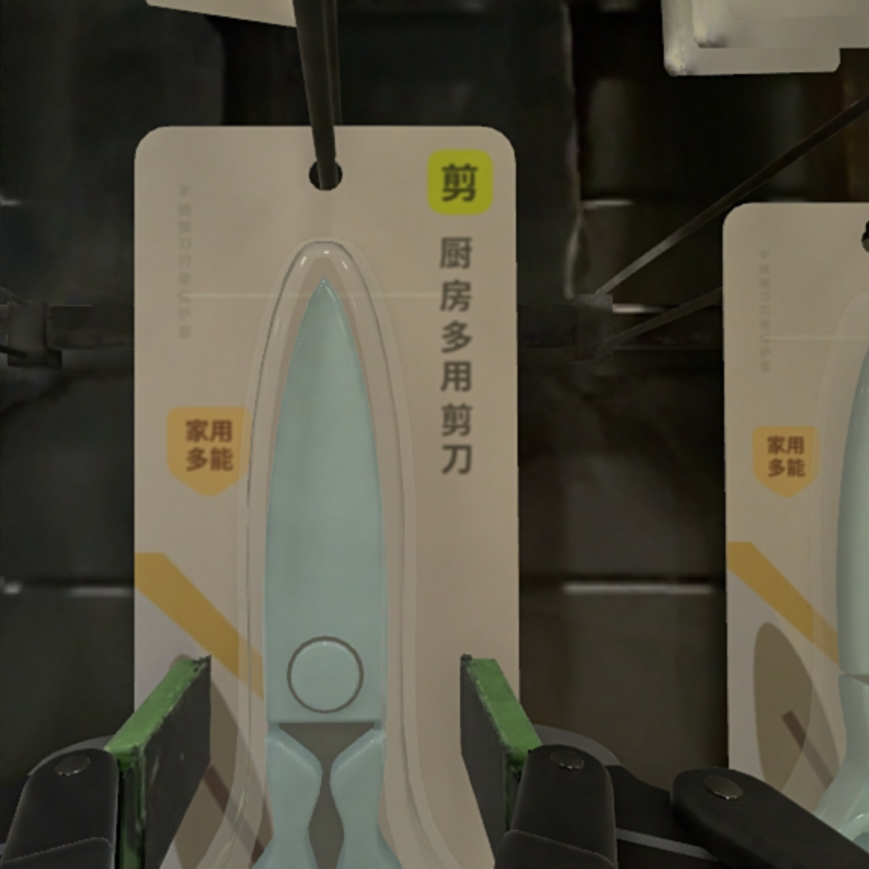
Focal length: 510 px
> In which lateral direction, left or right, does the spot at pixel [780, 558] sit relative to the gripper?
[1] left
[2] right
[2] right
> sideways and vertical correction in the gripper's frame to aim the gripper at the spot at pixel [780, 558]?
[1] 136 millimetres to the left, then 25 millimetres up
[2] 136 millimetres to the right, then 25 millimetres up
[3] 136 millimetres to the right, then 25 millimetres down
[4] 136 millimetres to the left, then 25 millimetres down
[2] 136 millimetres to the right, then 25 millimetres up
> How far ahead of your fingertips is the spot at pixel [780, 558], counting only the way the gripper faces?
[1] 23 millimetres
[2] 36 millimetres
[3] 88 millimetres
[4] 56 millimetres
[2] 36 millimetres
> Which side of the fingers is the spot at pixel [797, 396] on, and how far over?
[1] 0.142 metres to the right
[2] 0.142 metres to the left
[1] 0.142 metres to the right
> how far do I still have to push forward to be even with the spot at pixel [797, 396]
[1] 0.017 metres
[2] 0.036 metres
[2] 0.036 metres
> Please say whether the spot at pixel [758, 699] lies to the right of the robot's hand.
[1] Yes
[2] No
[1] Yes
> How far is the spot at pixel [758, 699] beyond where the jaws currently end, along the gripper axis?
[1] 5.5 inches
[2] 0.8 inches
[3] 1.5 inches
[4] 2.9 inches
[3] 1.5 inches
